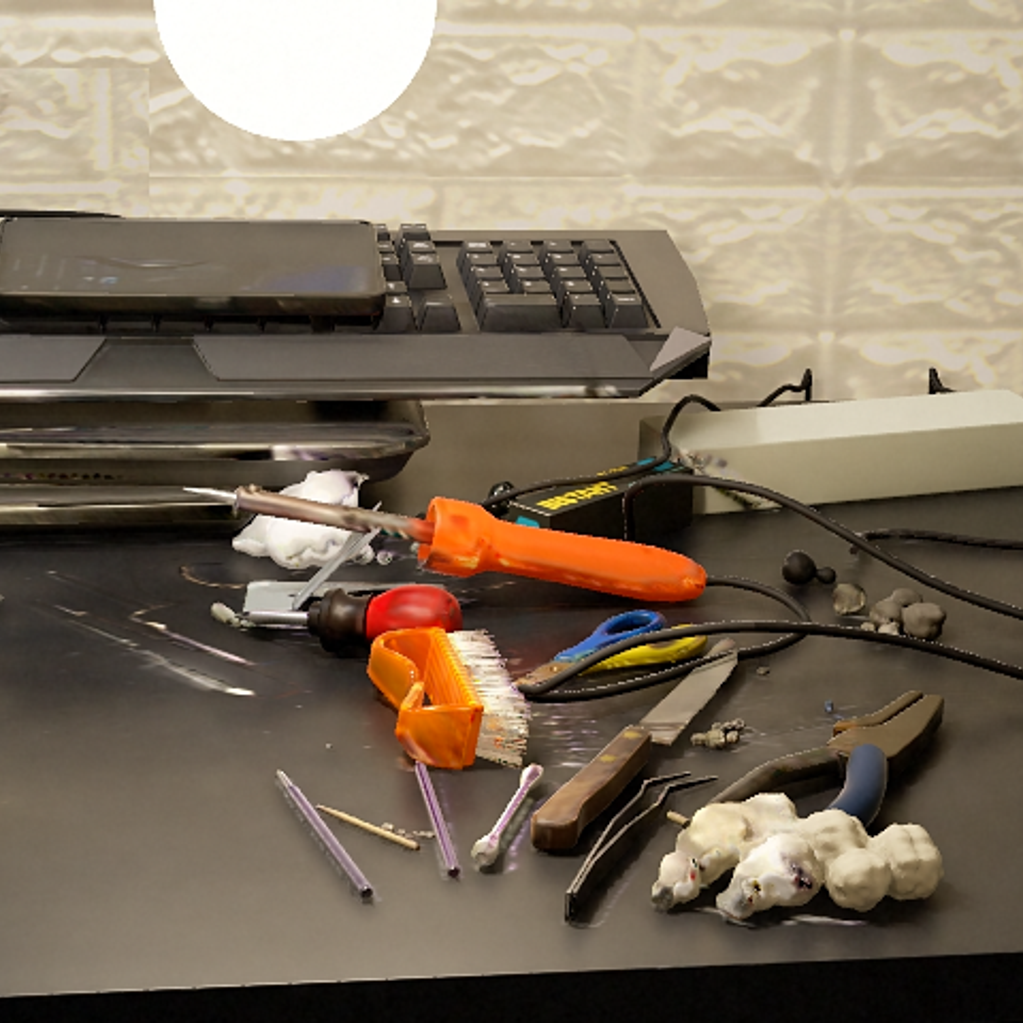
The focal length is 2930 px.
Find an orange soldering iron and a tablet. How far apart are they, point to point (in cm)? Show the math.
Orange soldering iron: at (634, 567), depth ≈ 117.3 cm
Tablet: at (284, 286), depth ≈ 124.7 cm
Gap in the image plane ≈ 18.9 cm
Depth gap = 124.7 - 117.3 = 7.4 cm
Straight-line distance = sqrt(gap in the image plane^2 + depth gap^2) = sqrt(18.9^2 + 7.4^2) = 20.3 cm
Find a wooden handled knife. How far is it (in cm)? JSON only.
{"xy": [616, 757], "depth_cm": 101.1}
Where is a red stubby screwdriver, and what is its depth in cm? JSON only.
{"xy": [342, 612], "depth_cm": 111.1}
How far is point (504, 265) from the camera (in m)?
1.338
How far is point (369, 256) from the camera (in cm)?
129.0
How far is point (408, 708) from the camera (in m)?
1.018
